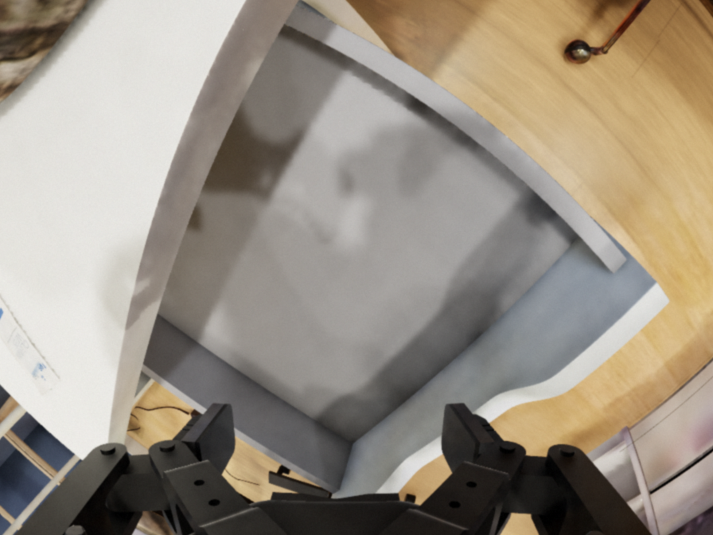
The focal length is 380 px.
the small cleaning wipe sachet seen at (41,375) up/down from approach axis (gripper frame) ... Down: 0.5 inches.
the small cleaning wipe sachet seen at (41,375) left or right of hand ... Left.
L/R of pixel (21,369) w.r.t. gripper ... Left.
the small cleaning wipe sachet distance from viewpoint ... 9.2 inches.
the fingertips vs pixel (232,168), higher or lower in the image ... Lower.
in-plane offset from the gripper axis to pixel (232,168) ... Left: 3.1 inches, up: 5.3 inches.
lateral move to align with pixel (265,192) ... Left: 2.1 inches.
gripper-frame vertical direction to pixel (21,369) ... Down.
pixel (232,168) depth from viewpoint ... 10.1 inches.
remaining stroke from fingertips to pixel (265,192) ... 5.0 inches.
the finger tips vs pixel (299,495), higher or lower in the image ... Higher.
